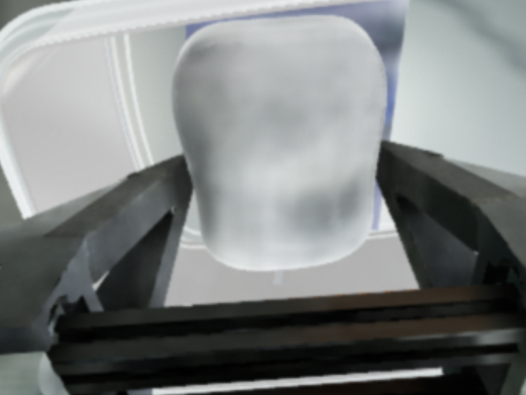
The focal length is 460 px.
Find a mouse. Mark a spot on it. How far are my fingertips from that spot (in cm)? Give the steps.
Where the fingertips would meet: at (282, 154), depth ≈ 15.7 cm
Mouse: at (262, 201), depth ≈ 13.1 cm
Forward = object depth - fingertip depth = 13.1 - 15.7 = -2.6 cm
Right of the fingertips ≈ -0.5 cm
Down from the fingertips ≈ 1.4 cm
Distance = √(forward² + right² + down²) = √((-2.6)² + (-0.5)² + 1.4²) = 3.0 cm
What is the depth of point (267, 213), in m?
0.134
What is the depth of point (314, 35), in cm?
11.7
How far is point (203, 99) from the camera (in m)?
0.119
